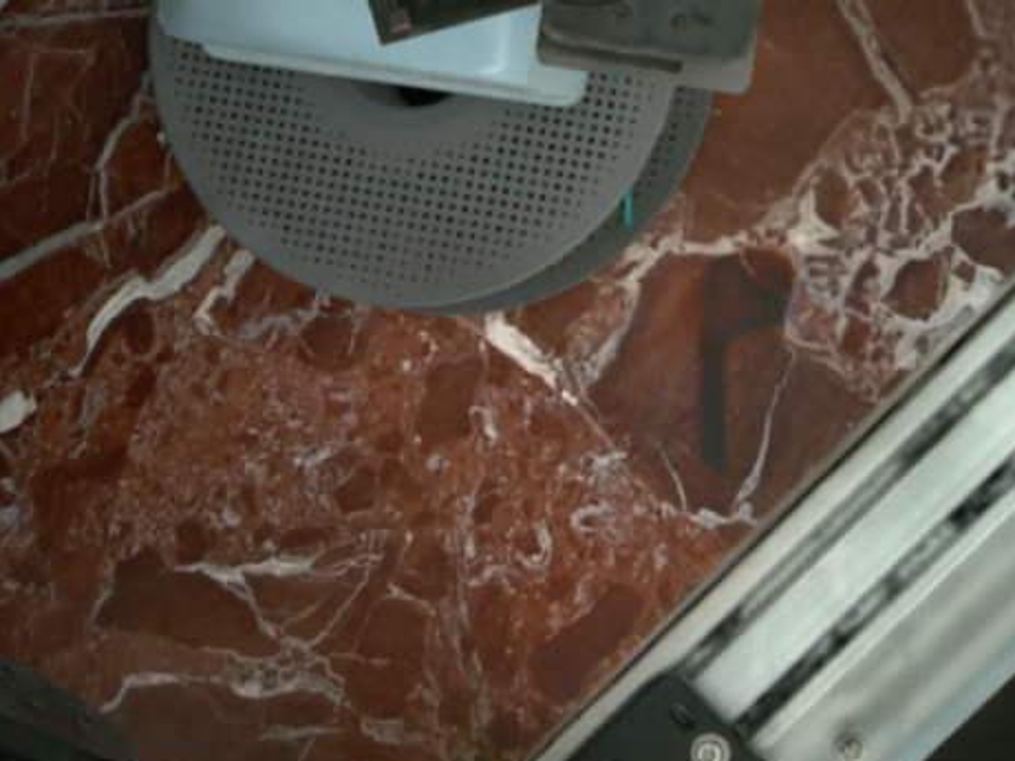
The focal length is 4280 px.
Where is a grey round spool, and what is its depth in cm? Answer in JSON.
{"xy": [276, 113], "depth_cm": 155.3}
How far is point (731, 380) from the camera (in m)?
1.58
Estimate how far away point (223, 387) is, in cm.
162.6
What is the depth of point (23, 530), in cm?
164.4
